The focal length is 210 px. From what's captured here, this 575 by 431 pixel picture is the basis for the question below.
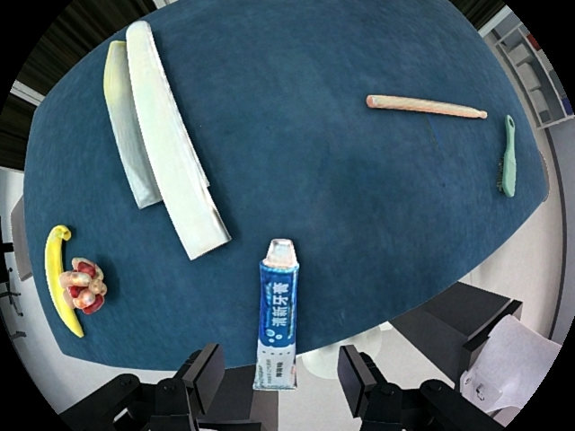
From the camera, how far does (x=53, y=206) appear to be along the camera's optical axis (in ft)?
0.630

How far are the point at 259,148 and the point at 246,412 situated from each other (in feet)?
1.196

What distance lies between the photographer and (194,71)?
0.203 m

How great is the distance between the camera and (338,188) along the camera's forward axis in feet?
0.668

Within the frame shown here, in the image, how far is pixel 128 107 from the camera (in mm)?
185

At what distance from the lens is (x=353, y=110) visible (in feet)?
0.677

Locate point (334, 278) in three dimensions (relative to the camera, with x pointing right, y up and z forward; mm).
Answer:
(48, -64, 201)

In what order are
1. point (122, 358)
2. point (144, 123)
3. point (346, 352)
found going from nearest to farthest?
point (346, 352) → point (144, 123) → point (122, 358)

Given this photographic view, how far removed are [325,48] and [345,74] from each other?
0.159ft

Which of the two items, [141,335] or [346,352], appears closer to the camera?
[346,352]

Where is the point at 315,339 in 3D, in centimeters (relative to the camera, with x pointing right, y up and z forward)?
(3.1, -13.5, 19.9)

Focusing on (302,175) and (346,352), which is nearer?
(346,352)

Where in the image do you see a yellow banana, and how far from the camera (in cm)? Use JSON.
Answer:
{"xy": [53, 250], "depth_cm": 16.8}

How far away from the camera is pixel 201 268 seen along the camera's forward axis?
198 millimetres

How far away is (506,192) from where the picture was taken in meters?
0.192

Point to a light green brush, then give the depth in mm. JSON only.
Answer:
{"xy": [508, 185], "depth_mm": 188}

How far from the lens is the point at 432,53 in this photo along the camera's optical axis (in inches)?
8.42

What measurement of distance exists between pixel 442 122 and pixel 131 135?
1.291 feet

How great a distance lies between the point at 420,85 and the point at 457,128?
3.17 inches

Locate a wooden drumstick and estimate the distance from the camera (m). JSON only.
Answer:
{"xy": [446, 109], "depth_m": 0.196}
